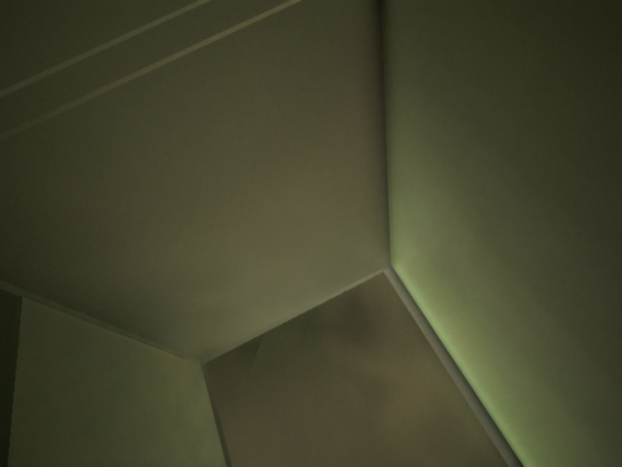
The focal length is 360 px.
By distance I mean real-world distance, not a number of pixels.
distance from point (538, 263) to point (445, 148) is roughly 8cm
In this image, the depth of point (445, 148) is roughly 20cm.
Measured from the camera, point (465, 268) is 26cm away.
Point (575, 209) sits 13cm from the camera.
